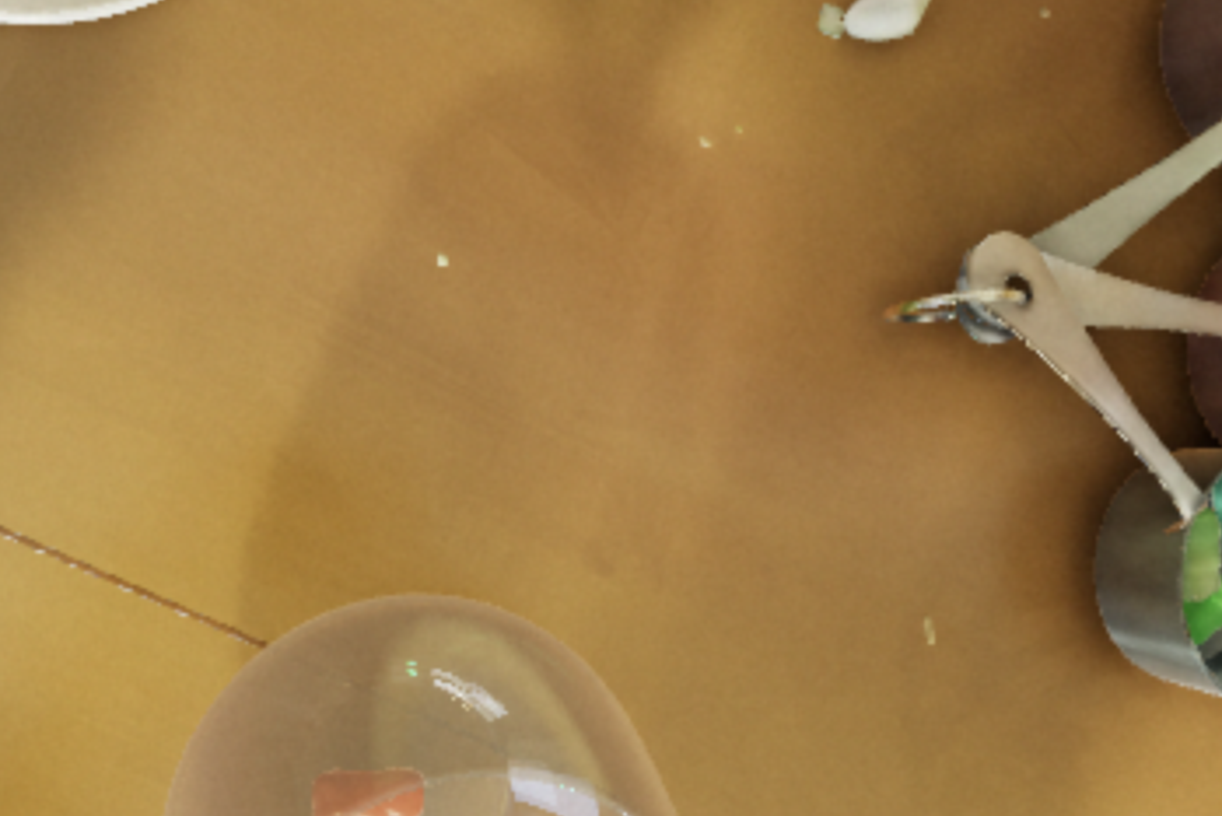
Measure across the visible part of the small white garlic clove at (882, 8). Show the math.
Real size ≈ 2.5 cm
Edges: (823, 8), (923, 8)
Size in the image = 923 − 823 = 100 px
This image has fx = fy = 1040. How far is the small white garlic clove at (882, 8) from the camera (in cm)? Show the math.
Depth = focal length × real size / size in the image = 1040 × 2.5 / 100 = 26.0 cm
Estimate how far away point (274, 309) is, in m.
0.230
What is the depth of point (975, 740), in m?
0.263
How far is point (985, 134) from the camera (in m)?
0.265
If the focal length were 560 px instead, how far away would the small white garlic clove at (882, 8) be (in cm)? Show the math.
Depth = focal length × real size / size in the image = 560 × 2.5 / 100 = 14.0 cm
